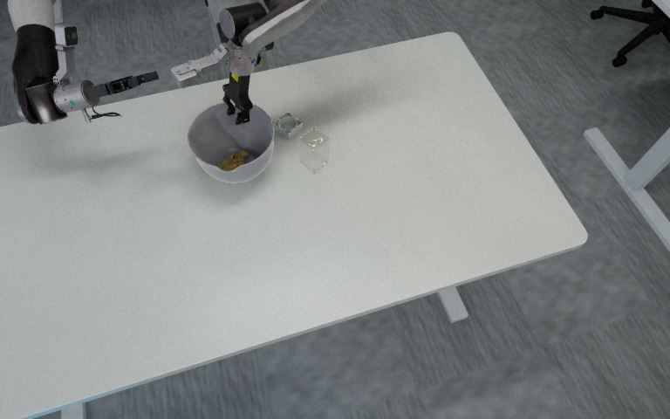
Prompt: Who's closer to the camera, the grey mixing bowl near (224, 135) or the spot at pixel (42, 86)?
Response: spot at pixel (42, 86)

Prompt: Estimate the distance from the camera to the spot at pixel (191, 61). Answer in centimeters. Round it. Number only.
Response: 100

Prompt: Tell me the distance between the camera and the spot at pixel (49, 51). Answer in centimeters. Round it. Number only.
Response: 112

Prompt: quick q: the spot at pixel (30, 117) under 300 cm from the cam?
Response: Yes.

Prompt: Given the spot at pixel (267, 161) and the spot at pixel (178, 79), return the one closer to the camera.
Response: spot at pixel (178, 79)

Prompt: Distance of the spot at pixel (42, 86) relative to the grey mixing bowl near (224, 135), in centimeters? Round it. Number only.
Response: 42

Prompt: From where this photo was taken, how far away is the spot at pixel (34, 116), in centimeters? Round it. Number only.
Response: 110

